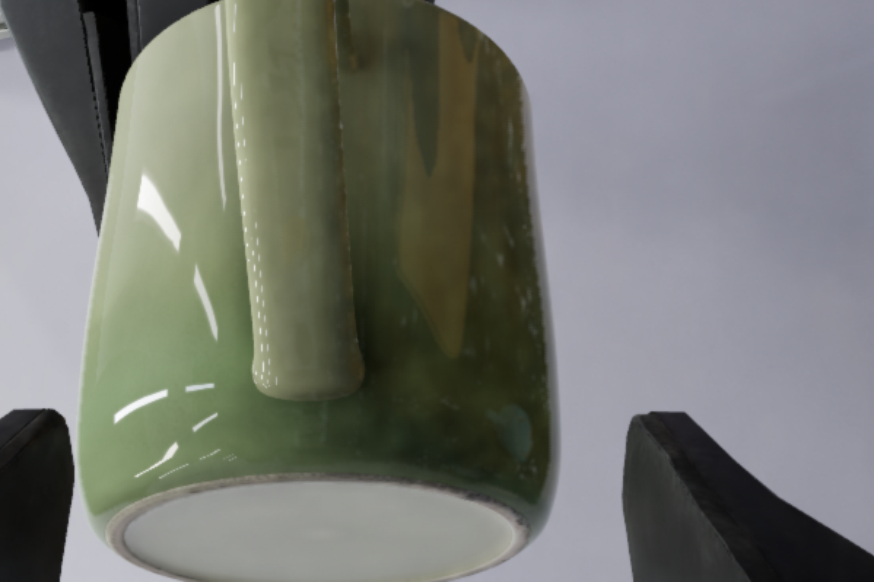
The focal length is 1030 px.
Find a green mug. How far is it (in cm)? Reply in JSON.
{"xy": [371, 177], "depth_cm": 16.5}
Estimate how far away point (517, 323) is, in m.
0.17
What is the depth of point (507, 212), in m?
0.18
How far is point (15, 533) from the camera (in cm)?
10.3
